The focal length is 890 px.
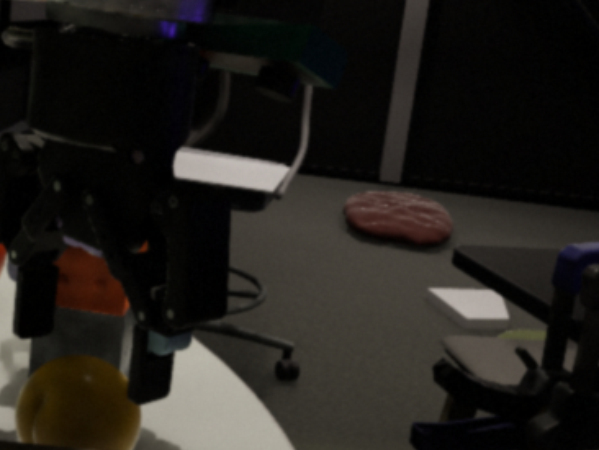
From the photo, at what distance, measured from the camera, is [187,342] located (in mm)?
394

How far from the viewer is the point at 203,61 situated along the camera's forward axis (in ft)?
1.56

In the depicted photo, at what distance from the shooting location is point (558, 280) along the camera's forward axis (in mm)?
613

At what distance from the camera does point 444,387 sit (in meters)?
0.59

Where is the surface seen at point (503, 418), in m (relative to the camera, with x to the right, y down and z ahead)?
(0.140, 0.134, 0.639)

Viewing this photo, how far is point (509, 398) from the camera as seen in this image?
0.61m

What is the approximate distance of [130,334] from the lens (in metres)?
0.55

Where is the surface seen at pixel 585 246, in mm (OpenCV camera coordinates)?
(188, 14, 612)

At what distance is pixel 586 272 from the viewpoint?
1.906ft

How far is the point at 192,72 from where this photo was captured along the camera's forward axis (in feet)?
1.30

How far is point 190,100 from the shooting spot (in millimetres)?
400

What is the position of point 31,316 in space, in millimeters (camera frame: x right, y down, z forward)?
(-139, 47, 454)
